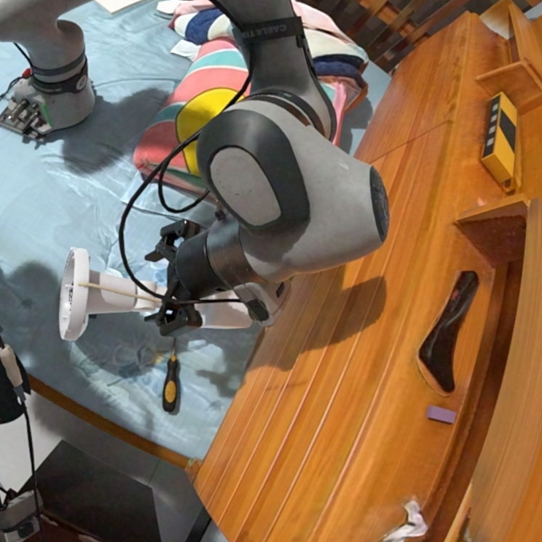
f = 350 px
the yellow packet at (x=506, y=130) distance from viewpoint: 0.548 m.
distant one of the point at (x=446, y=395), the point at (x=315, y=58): The point at (x=315, y=58).
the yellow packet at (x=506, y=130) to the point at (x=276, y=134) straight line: 0.576 m.
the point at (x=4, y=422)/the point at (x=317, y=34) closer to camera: The point at (x=4, y=422).
